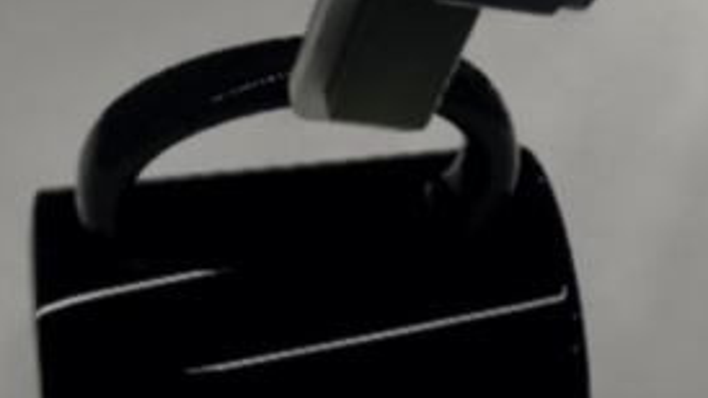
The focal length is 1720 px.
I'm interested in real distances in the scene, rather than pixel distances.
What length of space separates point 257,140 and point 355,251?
0.161 meters

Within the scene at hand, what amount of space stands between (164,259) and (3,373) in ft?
0.348

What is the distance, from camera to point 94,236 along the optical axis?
0.294 meters

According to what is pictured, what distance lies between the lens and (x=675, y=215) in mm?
442

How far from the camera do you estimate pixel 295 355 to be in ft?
0.980

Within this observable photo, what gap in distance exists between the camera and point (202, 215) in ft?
1.024

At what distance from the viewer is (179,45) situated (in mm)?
498

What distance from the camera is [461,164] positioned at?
307mm

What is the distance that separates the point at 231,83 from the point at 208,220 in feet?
0.131

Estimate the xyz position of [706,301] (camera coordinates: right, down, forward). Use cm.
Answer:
(8.6, 2.5, 41.8)

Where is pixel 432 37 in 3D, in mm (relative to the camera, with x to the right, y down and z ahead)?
(11, -22, 231)

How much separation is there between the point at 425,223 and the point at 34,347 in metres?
0.073

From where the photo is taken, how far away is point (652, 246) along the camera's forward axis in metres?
0.433

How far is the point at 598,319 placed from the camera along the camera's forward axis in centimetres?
41.2
